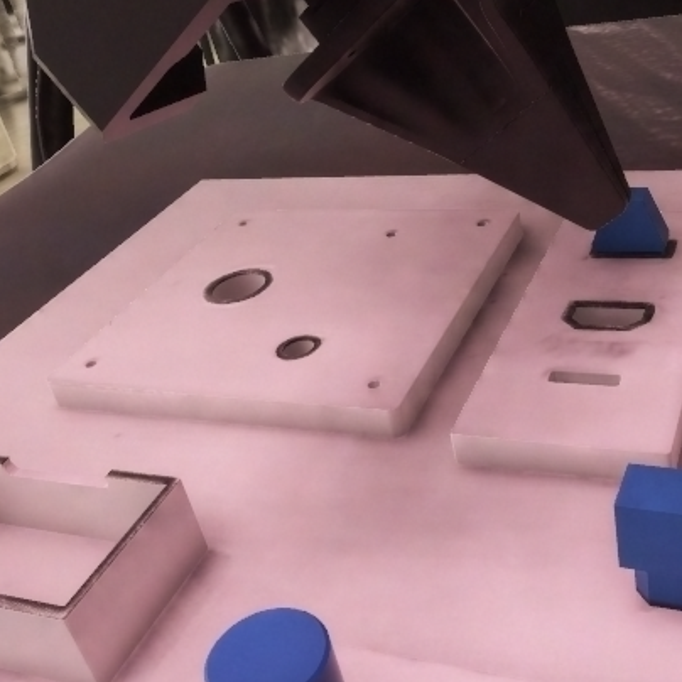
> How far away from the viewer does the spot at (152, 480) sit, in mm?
207 mm
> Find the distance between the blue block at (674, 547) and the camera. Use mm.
161 mm
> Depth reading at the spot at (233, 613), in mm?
197 mm
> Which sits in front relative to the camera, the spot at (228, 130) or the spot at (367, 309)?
the spot at (367, 309)
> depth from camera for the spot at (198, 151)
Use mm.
480 mm
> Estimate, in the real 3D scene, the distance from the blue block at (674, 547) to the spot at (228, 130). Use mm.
383 mm
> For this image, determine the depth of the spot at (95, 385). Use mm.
272 mm
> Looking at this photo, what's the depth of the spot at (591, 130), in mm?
217 mm
